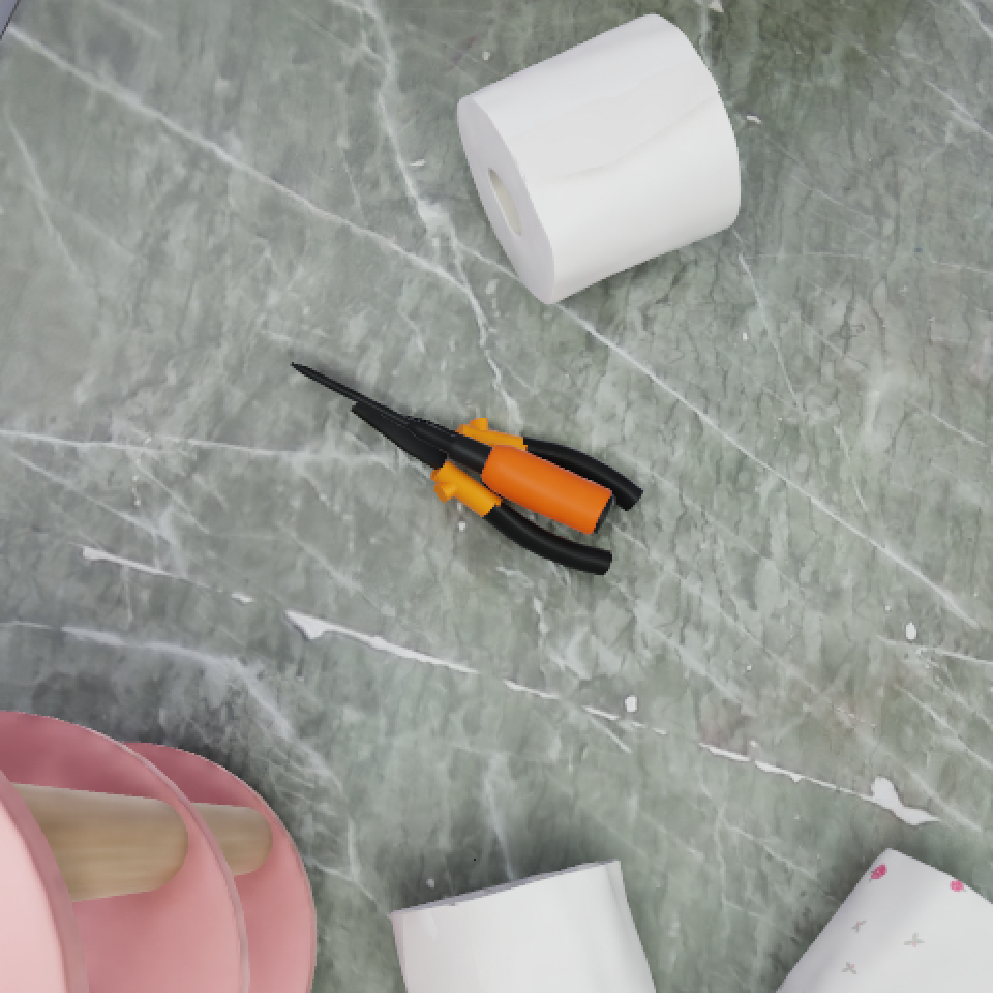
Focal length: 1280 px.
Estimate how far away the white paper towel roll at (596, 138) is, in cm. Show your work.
Real span: about 10.6 cm
Opposite edges: (560, 53), (649, 259)
Span in the image = sqrt((649 - 560)^2 + (259 - 53)^2) = 224 px
Distance = focal length * real span / span in the image = 1280 * 10.6 / 224 = 60.6 cm
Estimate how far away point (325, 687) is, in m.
0.62
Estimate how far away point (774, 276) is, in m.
0.68
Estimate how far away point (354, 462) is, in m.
0.66
